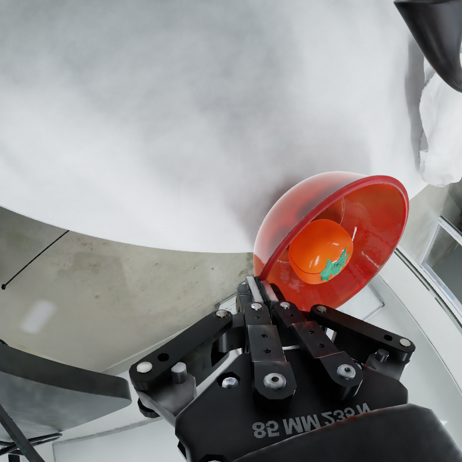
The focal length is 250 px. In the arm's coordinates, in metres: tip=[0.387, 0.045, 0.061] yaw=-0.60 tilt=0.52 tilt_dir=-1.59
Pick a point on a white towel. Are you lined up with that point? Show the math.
White towel: pixel (451, 141)
Spot straight below the gripper: (219, 230)
Offset right in the picture ≈ 0.265 m
Offset up in the picture ≈ 0.109 m
Picture right, in the arm's axes = (cos(yaw), sin(yaw)) = (cos(-0.60), sin(-0.60)) = (0.825, -0.565)
Picture up, in the arm's axes = (-sin(yaw), cos(yaw)) = (0.565, 0.825)
Move = offset right × picture right + offset up × picture up = 0.265 × (0.825, -0.565) + 0.109 × (0.565, 0.825) = (0.280, -0.060) m
Target = tip + move = (0.387, 0.045) + (0.280, -0.060) = (0.667, -0.015) m
Distance to move = √(0.280² + (-0.060)²) = 0.286 m
Lined up (within 0.02 m)? 0.286 ≥ 0.02, so no
